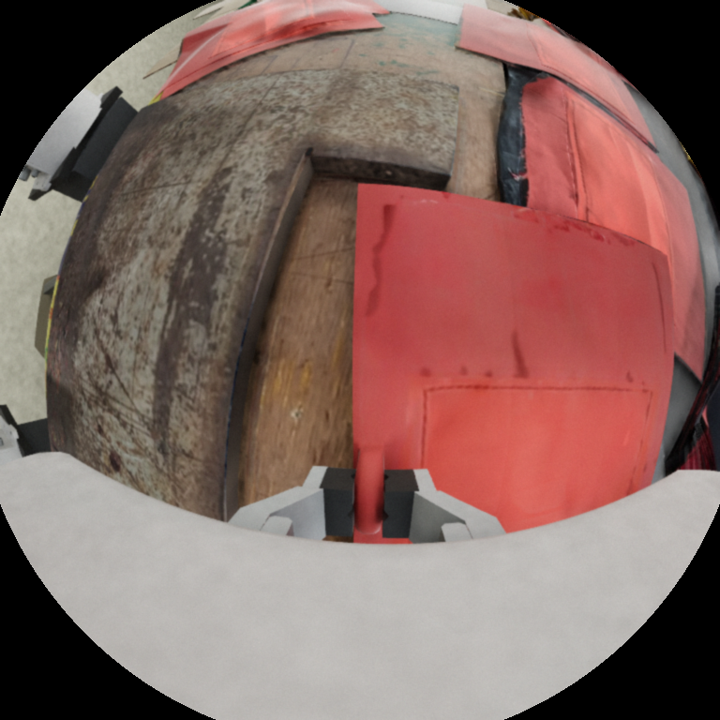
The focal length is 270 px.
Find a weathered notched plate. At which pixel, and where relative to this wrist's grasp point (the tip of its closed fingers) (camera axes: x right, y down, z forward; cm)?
(160,257), offset (-11.2, -10.0, 2.3)

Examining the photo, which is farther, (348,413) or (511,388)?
(348,413)

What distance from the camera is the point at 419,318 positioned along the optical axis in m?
0.102

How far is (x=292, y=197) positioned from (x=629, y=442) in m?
0.234

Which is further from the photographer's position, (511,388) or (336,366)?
(336,366)

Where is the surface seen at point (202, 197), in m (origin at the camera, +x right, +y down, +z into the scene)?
(-0.086, -0.088, 0.109)

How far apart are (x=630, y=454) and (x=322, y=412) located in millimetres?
191

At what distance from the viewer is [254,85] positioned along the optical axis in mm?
107

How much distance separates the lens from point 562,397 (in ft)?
0.337

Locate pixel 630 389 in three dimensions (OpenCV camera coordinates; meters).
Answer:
(0.155, 0.017, 0.096)

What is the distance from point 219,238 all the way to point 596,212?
0.214m

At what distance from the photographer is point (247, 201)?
0.108 meters

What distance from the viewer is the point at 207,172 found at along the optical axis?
10.8 cm

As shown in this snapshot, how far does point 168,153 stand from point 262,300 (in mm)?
143

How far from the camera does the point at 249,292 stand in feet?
0.354

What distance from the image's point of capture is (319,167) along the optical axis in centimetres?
11.5

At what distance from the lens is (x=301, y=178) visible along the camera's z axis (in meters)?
0.110
